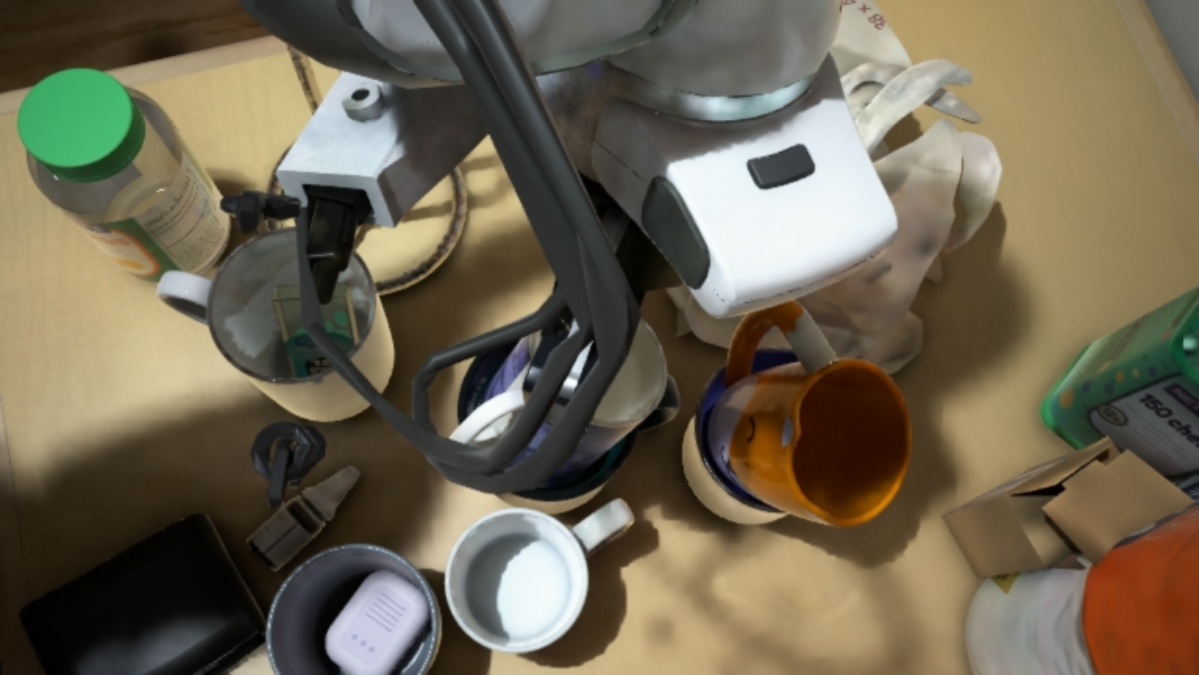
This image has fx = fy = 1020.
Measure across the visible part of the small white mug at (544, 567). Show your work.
True span ~ 7.3 cm
Endpoints: (471, 525), (586, 592)
Apparent span = sqrt((586 - 471)**2 + (592 - 525)**2) = 133 px
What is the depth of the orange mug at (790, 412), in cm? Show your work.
True span ~ 11.5 cm
Endpoints: (727, 362), (894, 495)
Apparent span = sqrt((894 - 727)**2 + (495 - 362)**2) = 213 px
Distance = focal length * true span / apparent span = 1020 * 11.5 / 213 = 55.1 cm
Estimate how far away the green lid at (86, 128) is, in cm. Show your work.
True span ~ 6.1 cm
Endpoints: (42, 81), (123, 169)
Apparent span = sqrt((123 - 42)**2 + (169 - 81)**2) = 120 px
Distance = focal length * true span / apparent span = 1020 * 6.1 / 120 = 51.9 cm
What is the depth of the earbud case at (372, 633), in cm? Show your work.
True span ~ 6.0 cm
Endpoints: (346, 670), (410, 582)
Apparent span = sqrt((410 - 346)**2 + (670 - 582)**2) = 109 px
Distance = focal length * true span / apparent span = 1020 * 6.0 / 109 = 56.1 cm
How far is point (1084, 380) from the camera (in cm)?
63.1
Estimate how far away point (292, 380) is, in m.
0.53
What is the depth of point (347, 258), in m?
0.29
